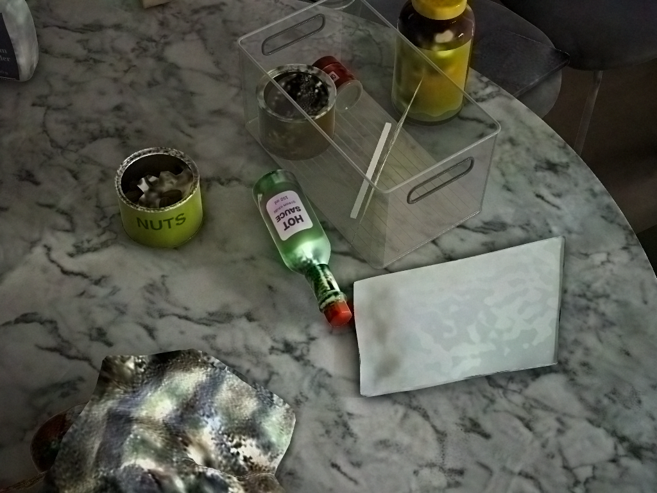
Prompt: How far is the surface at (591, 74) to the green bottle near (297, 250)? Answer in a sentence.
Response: It comes to 145 cm.

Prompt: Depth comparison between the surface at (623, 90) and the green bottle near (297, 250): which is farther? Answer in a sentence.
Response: The surface at (623, 90) is the farther one.

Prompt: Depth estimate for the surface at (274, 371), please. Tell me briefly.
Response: Roughly 110 cm from the viewpoint.

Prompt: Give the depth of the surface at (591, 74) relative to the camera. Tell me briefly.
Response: 242 cm from the camera.

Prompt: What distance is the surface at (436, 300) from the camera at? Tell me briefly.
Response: Roughly 113 cm.

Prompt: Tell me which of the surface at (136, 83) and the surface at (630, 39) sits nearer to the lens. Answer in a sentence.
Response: It's the surface at (136, 83).

